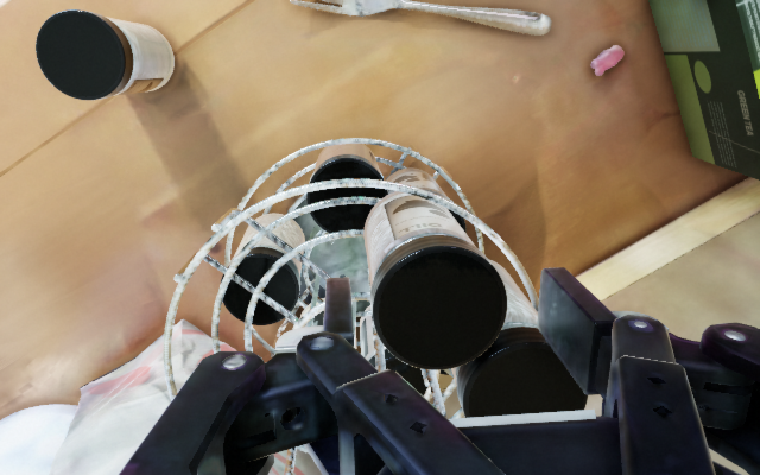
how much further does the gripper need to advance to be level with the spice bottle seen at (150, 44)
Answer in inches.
8 inches

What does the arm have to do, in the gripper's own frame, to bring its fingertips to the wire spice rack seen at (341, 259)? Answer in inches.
left by 1 inch; down by 3 inches; forward by 9 inches

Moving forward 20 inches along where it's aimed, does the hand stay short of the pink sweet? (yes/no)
no

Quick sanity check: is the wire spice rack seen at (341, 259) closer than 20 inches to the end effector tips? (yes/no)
yes

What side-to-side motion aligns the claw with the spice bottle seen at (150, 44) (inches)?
left by 6 inches

